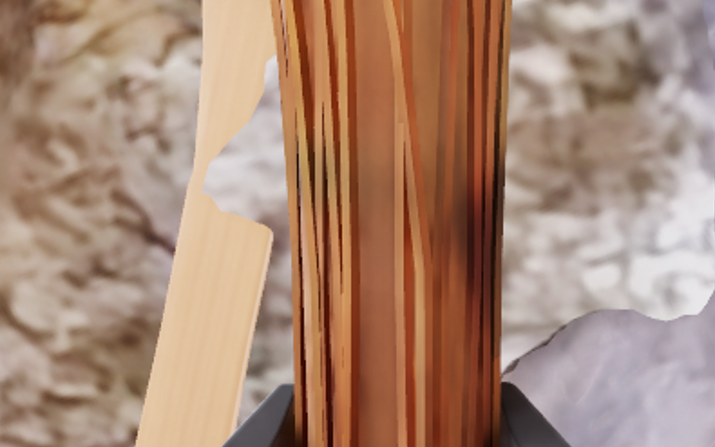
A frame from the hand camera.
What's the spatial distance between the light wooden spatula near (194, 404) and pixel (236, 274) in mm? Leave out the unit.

36

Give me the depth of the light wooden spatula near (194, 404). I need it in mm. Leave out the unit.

210

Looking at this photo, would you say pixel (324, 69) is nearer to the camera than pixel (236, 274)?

yes

